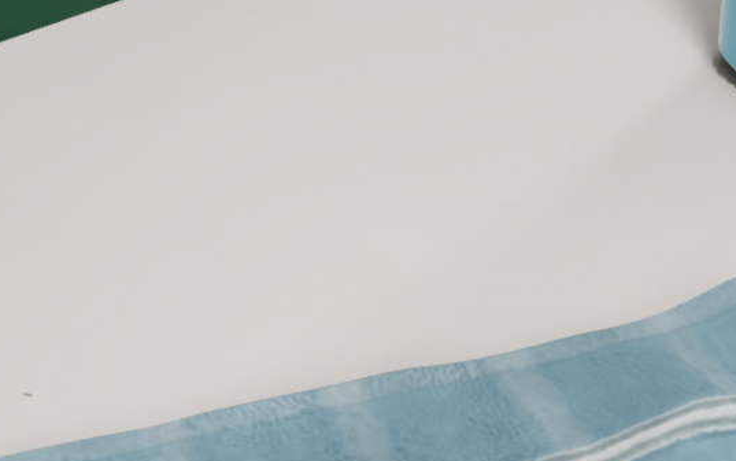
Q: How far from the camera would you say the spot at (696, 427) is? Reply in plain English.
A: In this image, the depth of the spot at (696, 427) is roughly 451mm.
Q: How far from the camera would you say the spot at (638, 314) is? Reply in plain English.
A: Looking through the camera, the spot at (638, 314) is about 511mm away.
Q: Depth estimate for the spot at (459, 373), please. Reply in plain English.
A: The spot at (459, 373) is at a depth of 484mm.
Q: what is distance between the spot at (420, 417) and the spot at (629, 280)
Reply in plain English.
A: The actual distance between the spot at (420, 417) and the spot at (629, 280) is close to 92mm.
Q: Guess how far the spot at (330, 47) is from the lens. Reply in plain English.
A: The distance from the camera to the spot at (330, 47) comes out to 652mm.
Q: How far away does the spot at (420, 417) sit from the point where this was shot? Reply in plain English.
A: The picture puts the spot at (420, 417) at a depth of 469mm.
